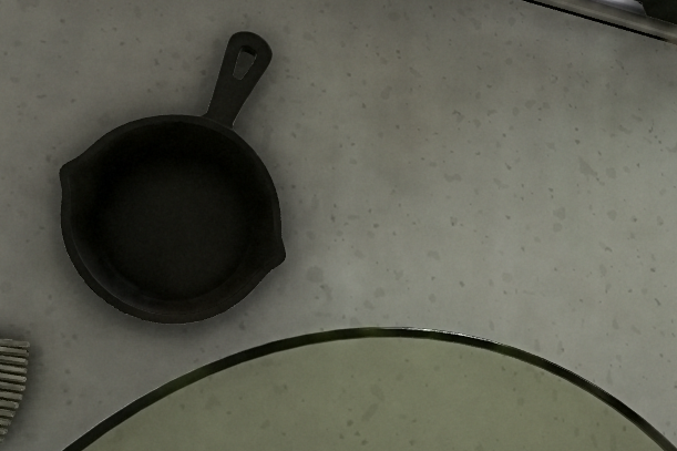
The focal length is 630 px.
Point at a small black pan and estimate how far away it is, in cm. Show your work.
Pixel: (216, 216)
Opposite edges: (142, 118), (264, 277)
Size in pixels = √((264 − 142)² + (277 − 118)²) = 200 px
True size ≈ 8.9 cm
Depth = focal length × true size / size in pixels = 630 × 8.9 / 200 = 28.0 cm
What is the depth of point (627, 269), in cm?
36.0
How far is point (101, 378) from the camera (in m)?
0.272
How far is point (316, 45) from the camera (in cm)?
34.0
